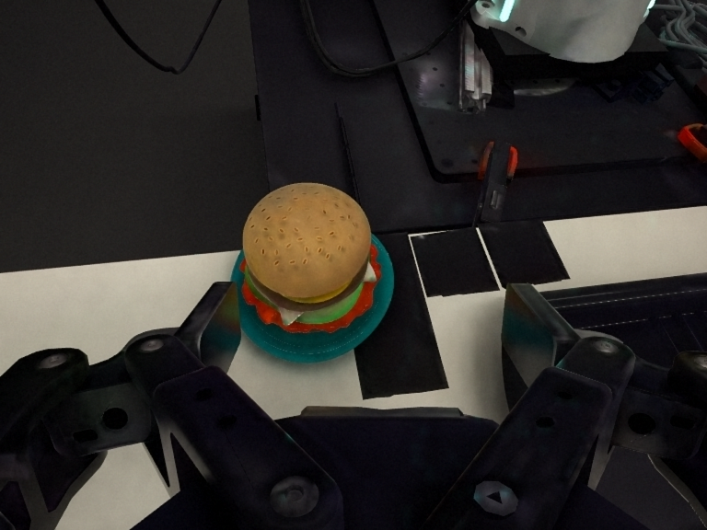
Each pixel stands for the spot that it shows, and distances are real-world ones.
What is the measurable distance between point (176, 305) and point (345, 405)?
0.115 m

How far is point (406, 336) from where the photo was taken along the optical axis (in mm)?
272

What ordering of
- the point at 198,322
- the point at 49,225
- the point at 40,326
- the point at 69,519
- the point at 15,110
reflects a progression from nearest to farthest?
the point at 198,322, the point at 69,519, the point at 40,326, the point at 49,225, the point at 15,110

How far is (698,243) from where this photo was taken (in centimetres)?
33.4

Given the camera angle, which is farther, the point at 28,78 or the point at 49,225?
the point at 28,78

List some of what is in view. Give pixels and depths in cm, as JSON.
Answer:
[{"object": "toy hamburger", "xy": [314, 254], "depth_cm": 21.4}]

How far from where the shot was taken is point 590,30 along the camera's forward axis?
0.395 m

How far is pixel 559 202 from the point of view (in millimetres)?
400

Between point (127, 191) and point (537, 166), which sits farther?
point (127, 191)

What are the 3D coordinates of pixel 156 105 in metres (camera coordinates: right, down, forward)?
(-0.624, -0.505, 1.436)

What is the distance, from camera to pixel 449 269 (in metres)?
0.300

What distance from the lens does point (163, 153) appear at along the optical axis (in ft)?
4.384

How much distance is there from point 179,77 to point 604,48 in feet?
4.706

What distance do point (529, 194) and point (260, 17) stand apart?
1.137 ft

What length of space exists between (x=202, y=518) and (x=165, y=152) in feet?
4.699

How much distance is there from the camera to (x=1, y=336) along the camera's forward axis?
9.75 inches

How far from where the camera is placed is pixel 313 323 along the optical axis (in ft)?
0.789

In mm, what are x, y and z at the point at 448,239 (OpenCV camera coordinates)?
(65, -17, 312)
